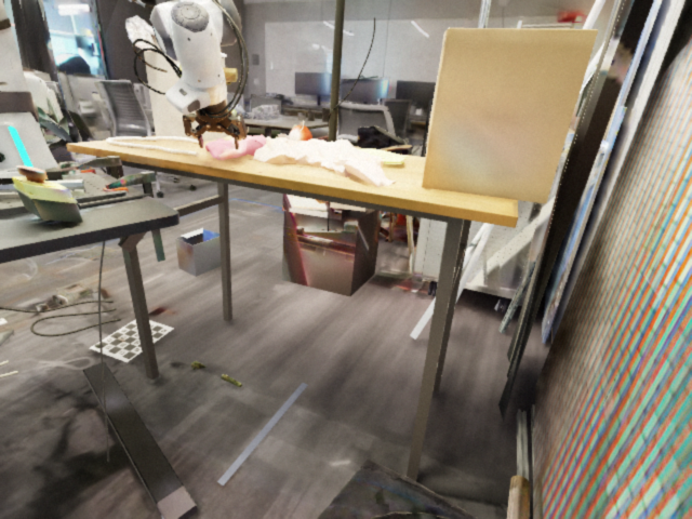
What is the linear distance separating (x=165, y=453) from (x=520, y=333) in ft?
4.373

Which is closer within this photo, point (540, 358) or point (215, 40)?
point (215, 40)

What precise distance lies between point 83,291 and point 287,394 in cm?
129.6

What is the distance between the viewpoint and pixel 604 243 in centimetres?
102.8

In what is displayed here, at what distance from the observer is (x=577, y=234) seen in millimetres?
1637

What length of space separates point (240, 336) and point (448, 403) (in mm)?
956

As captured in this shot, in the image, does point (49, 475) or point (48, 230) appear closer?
point (48, 230)

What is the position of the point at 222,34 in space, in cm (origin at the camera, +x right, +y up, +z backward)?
(-26.9, 49.0, -80.8)

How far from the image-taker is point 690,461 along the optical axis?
1.428ft

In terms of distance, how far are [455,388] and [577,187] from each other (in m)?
0.899

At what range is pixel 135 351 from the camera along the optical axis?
1577mm

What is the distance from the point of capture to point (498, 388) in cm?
153.2

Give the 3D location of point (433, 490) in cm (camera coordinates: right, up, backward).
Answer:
(26.1, -69.3, -111.6)

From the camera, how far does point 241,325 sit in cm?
181.4

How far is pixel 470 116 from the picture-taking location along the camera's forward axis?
2.467 ft

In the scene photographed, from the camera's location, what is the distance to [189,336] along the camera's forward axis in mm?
1711
